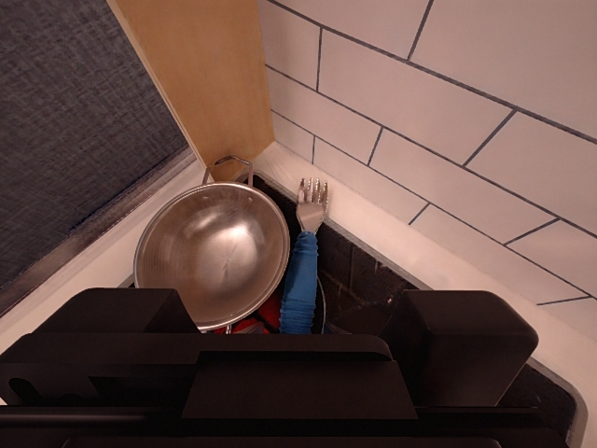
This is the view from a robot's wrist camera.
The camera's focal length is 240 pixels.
The surface at (359,126) sits 0.135 m from the gripper's fingertips.
Along where the gripper points, the separation between its tips and the wok is 0.049 m.
Relative to where the jaws point in the wrist view, the wok is 0.024 m up.
